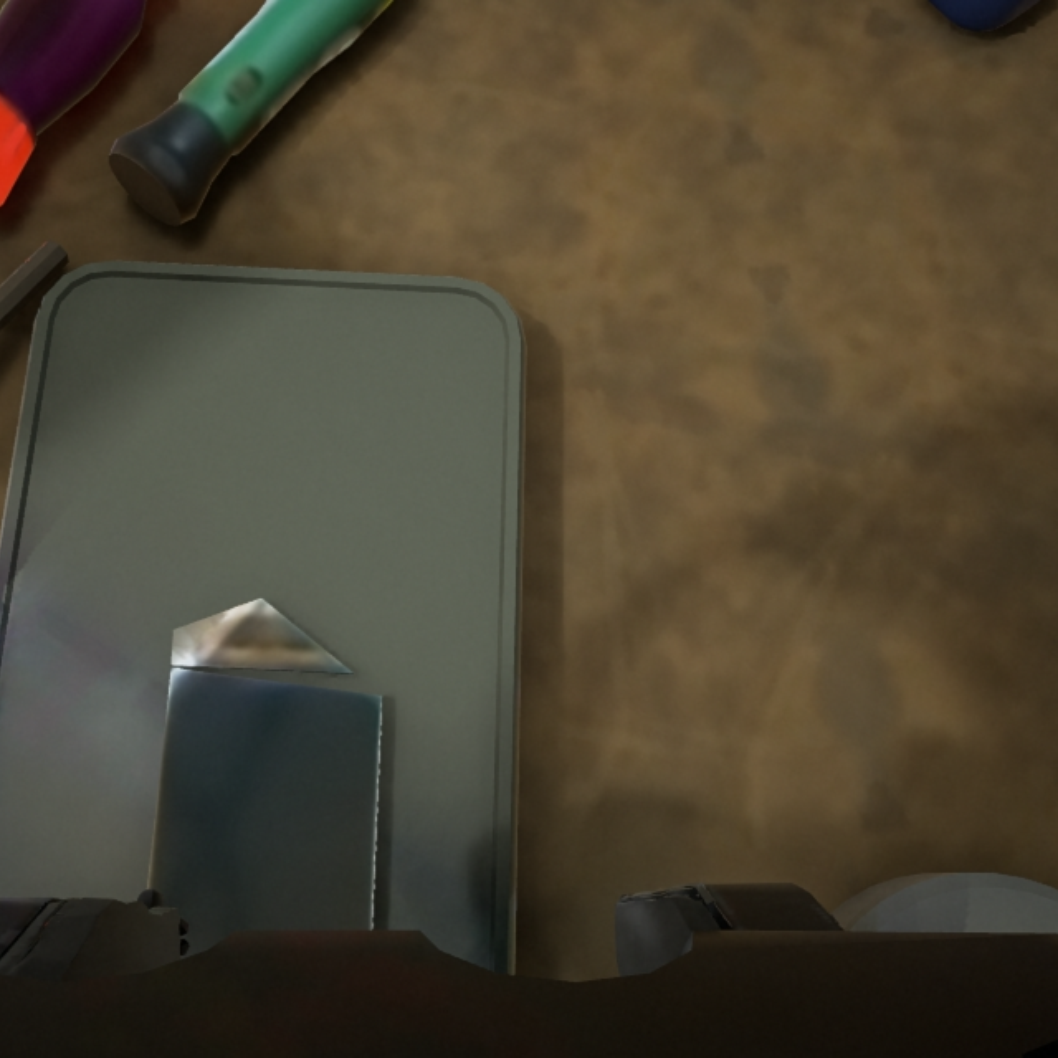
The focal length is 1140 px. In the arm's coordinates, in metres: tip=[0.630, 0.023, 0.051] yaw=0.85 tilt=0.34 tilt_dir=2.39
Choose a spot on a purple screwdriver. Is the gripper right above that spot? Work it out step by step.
Purple screwdriver: at (2, 88)
Going straight down, the gripper lands at: (391, 912)
Gap right in the image ≈ -0.066 m
Gap up in the image ≈ 0.133 m
Image right, in the arm's axes = (cos(yaw), sin(yaw)) = (cos(0.85), sin(0.85)) = (0.660, 0.751)
Image up, in the arm's axes = (-sin(yaw), cos(yaw)) = (-0.751, 0.660)
Move = gap right × image right + gap up × image up = -0.066 × (0.660, 0.751) + 0.133 × (-0.751, 0.660) = (-0.143, 0.038) m
Goal = tip + move = (0.630, 0.023) + (-0.143, 0.038) = (0.487, 0.061) m
Length of the move = √((-0.143)² + 0.038²) = 0.148 m
Lined up (within 0.02 m)? 0.148 ≥ 0.02, so no
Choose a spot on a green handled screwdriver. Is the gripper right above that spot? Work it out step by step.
Green handled screwdriver: at (242, 88)
Going straight down, the gripper lands at: (391, 912)
Gap right in the image ≈ -0.025 m
Gap up in the image ≈ 0.135 m
Image right, in the arm's axes = (cos(yaw), sin(yaw)) = (cos(0.85), sin(0.85)) = (0.660, 0.751)
Image up, in the arm's axes = (-sin(yaw), cos(yaw)) = (-0.751, 0.660)
Move = gap right × image right + gap up × image up = -0.025 × (0.660, 0.751) + 0.135 × (-0.751, 0.660) = (-0.118, 0.070) m
Goal = tip + move = (0.630, 0.023) + (-0.118, 0.070) = (0.512, 0.093) m
Length of the move = √((-0.118)² + 0.070²) = 0.137 m
Lined up (within 0.02 m)? 0.137 ≥ 0.02, so no
